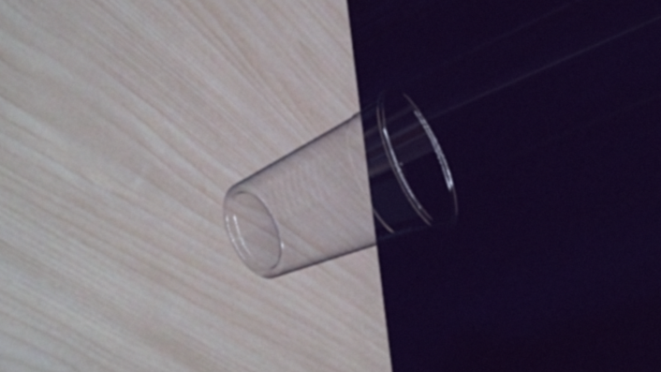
From this vantage point, how far off is the clear plastic cup at <302, 223>?
A. 58 centimeters B. 37 centimeters
-> B
What's the depth of pixel <481, 84> in this frame?
A. 180 centimeters B. 86 centimeters C. 41 centimeters
-> A
Say the depth of pixel <371, 314>.
A. 74 centimeters B. 112 centimeters C. 49 centimeters D. 169 centimeters
-> C
what depth is pixel <563, 200> at
A. 95 centimeters B. 155 centimeters
-> B
Give me the depth of pixel <115, 119>.
A. 57 centimeters B. 155 centimeters C. 94 centimeters D. 35 centimeters
-> D
20 centimeters — is pixel <177, 204> closer than that to the camera?
A. Yes B. No
-> B
What depth would a depth sensor at the camera report for pixel <513, 315>?
A. 149 centimeters B. 239 centimeters C. 384 centimeters D. 93 centimeters
-> A
Estimate the real-world distance between the clear plastic cup at <302, 223> and pixel <481, 84>.
A. 68 centimeters B. 327 centimeters C. 149 centimeters
-> C
